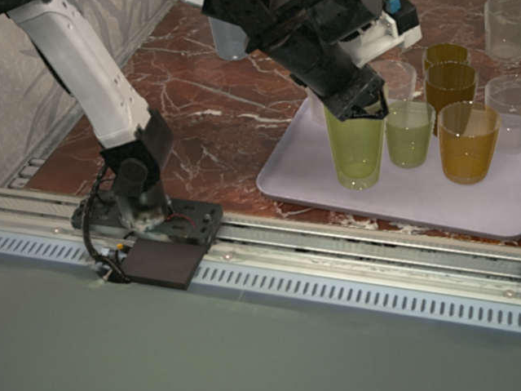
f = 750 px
The longest visible dimension of the amber short glass at (456, 122) is 11.4 centimetres.
The real-world width of the amber short glass at (456, 122) is close to 7.6 centimetres.
In this image, the depth of the amber short glass at (456, 122) is roughly 104.4 centimetres.
The light green short glass at (415, 140) sits 103.0 centimetres from the camera.
